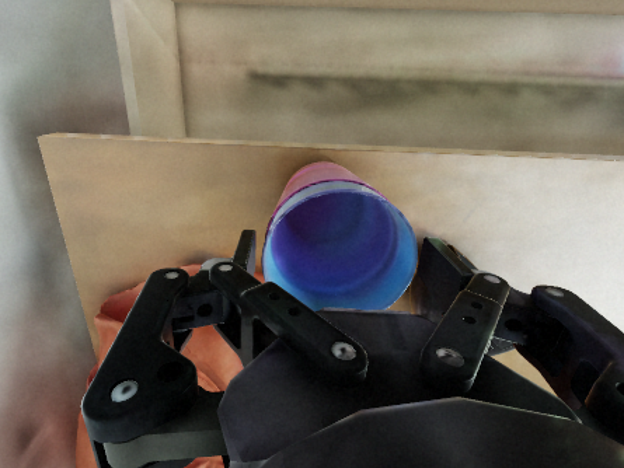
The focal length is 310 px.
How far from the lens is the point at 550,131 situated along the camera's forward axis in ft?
1.532

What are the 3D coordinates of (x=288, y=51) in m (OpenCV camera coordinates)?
(-0.036, -0.239, 0.395)

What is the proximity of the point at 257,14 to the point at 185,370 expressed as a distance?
0.433 meters

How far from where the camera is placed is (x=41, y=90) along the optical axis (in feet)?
0.878

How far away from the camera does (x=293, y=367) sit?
0.263 ft

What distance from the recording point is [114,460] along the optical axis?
66 mm

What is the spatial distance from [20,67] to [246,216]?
241 mm

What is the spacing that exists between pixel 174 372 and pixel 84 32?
430 mm

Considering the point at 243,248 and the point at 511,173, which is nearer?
the point at 243,248

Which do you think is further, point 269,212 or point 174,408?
point 269,212

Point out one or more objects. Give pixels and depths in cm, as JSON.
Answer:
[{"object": "magenta cup", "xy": [338, 178], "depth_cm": 16.1}]

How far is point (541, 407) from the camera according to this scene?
0.262 ft

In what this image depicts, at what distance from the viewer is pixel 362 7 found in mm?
382

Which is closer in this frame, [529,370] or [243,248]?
[243,248]

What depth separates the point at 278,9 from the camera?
0.374m

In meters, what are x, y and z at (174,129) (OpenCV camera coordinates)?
(-0.185, -0.138, 0.387)

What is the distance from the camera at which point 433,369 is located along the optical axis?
79 millimetres

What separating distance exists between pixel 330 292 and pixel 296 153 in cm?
10.6
